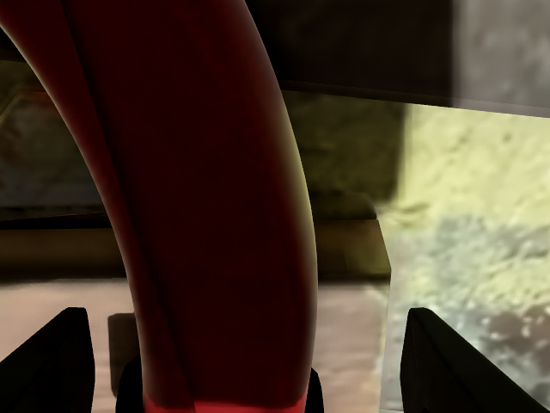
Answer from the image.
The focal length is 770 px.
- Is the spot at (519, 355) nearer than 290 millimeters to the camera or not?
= Yes.
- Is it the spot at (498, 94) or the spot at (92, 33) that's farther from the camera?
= spot at (498, 94)
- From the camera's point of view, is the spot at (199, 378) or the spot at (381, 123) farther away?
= spot at (381, 123)
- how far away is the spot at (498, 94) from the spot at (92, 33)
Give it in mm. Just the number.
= 64
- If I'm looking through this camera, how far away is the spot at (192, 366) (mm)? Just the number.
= 114
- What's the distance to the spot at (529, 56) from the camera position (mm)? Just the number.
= 115
